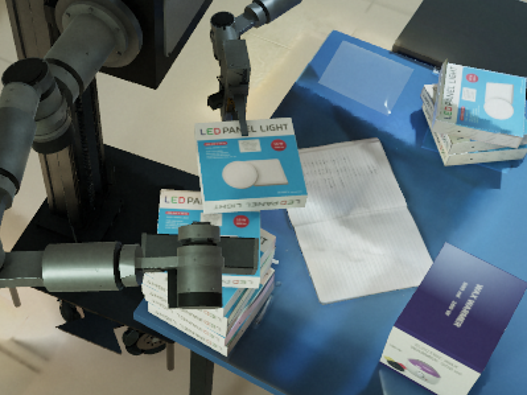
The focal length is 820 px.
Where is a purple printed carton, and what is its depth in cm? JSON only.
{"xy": [455, 303], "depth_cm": 140.4}
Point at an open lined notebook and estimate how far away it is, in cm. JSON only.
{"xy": [353, 205], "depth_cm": 171.8}
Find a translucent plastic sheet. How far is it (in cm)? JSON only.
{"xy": [379, 71], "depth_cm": 191.9}
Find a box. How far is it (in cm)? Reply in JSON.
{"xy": [164, 315], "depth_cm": 155.3}
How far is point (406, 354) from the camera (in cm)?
143.3
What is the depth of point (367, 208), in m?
1.71
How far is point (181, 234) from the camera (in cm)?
97.8
